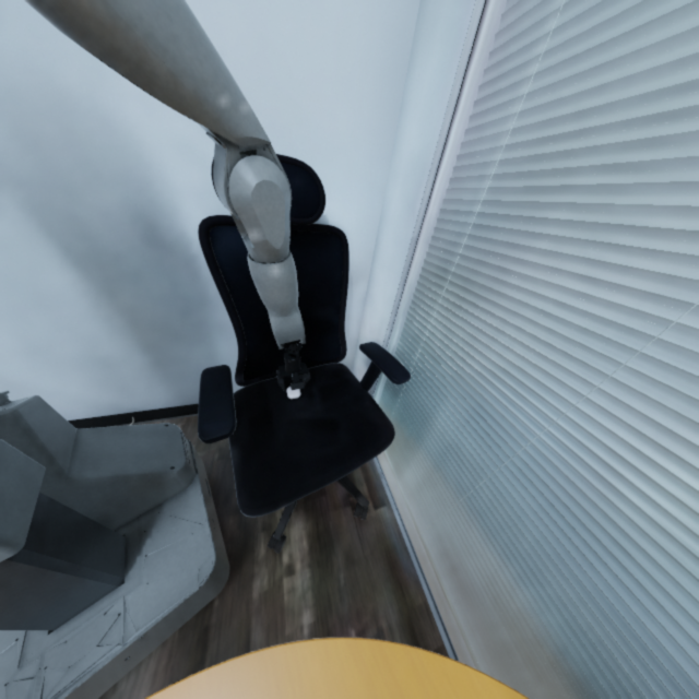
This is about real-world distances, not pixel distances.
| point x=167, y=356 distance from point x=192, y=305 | 30.3 cm. |
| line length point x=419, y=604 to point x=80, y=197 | 169.6 cm. |
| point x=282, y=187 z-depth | 34.7 cm. |
